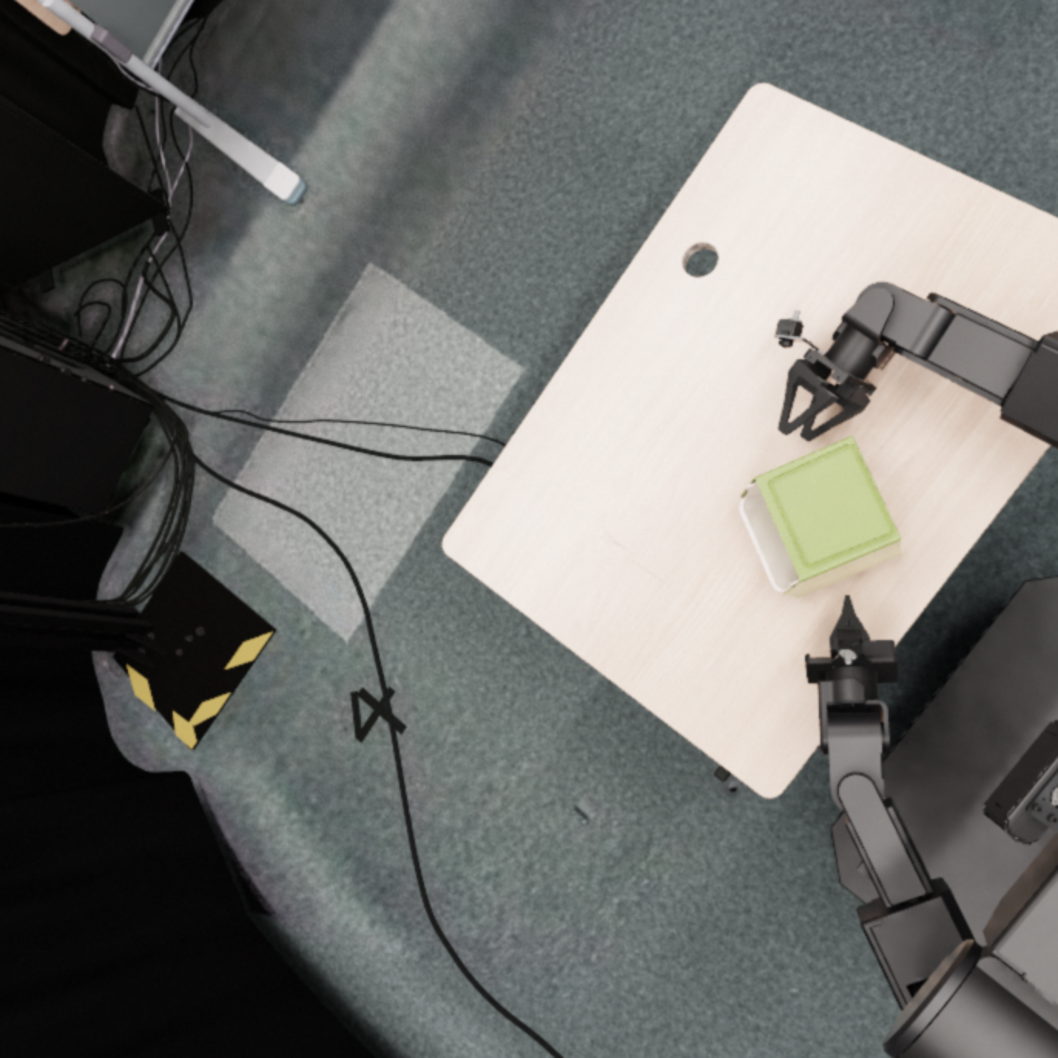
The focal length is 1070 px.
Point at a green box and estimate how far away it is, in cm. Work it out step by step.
Pixel: (810, 512)
Endpoints: (755, 547), (880, 493)
Span in pixels = √((880 - 755)² + (547 - 493)²) = 136 px
True span ≈ 16.9 cm
Depth = focal length × true span / span in pixels = 1070 × 16.9 / 136 = 133.0 cm
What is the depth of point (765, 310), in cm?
146.0
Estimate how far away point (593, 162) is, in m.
2.250
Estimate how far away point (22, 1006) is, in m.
1.754
